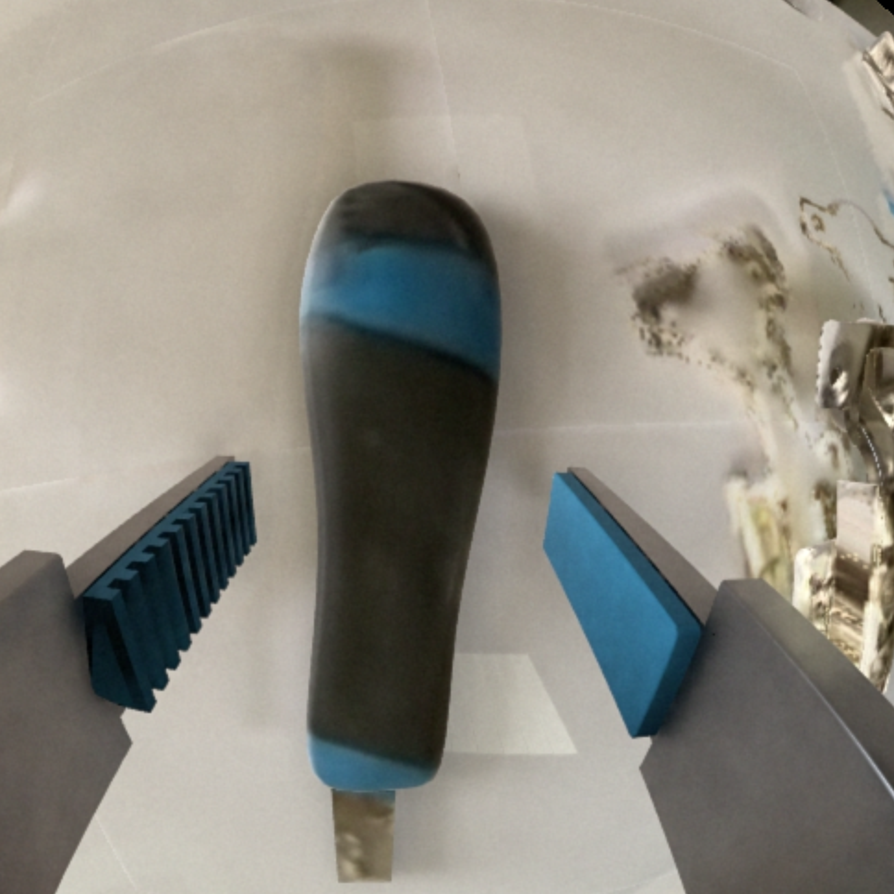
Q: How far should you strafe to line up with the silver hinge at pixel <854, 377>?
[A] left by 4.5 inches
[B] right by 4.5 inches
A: B
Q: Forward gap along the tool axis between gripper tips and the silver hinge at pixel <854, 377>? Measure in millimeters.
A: 9 millimeters.
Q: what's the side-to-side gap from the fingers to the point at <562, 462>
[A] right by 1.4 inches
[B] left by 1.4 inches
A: A
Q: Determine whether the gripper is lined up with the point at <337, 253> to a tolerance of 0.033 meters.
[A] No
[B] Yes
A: A
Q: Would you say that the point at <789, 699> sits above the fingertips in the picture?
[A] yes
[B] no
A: B
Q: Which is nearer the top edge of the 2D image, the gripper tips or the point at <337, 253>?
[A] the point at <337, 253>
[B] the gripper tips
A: A
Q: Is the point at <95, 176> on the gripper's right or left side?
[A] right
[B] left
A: B
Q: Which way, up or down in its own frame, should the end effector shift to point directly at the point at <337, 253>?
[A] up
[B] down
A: A
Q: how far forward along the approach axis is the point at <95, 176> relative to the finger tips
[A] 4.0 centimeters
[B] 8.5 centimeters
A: A
